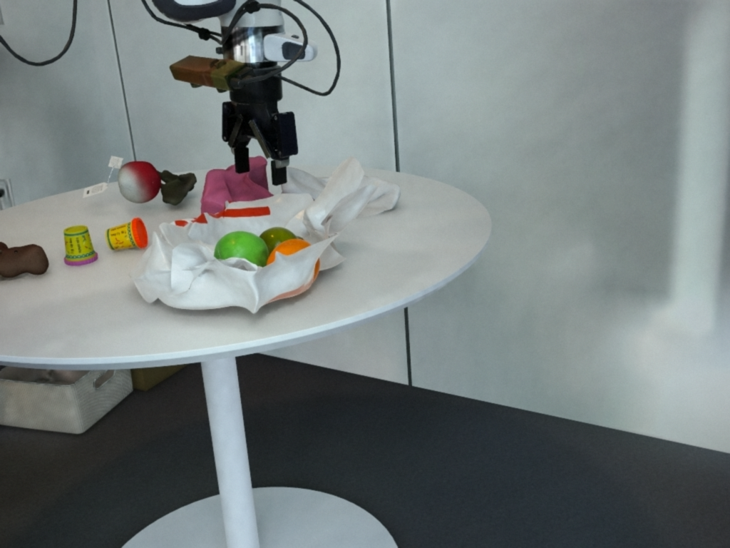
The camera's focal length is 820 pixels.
please estimate depth for the yellow tub @ (120, 240)
Report lengths in feet. Round it. 4 ft
please estimate depth for the surface at (69, 372)
Report lengths in feet. Round it. 9 ft
please estimate depth for the brown toy @ (21, 260)
Report lengths in feet. Round it. 4 ft
please estimate depth for the surface at (170, 259)
Report lengths in feet. Round it. 3 ft
please estimate depth for the surface at (161, 310)
Report lengths in feet. Round it. 4 ft
